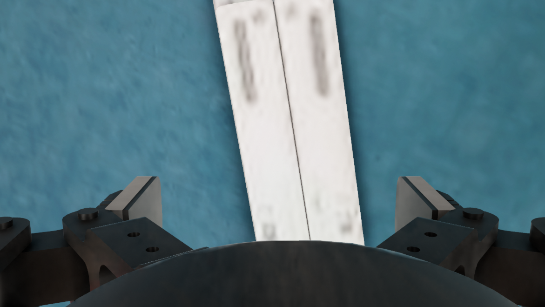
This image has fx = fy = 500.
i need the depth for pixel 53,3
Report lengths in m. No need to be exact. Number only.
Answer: 0.27
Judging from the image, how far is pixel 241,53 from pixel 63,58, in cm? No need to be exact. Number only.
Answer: 10
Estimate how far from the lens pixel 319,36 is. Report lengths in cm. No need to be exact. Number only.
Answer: 26
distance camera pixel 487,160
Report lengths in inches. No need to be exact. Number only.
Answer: 11
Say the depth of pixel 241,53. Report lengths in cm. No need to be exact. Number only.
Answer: 26
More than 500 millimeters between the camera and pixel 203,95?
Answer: No
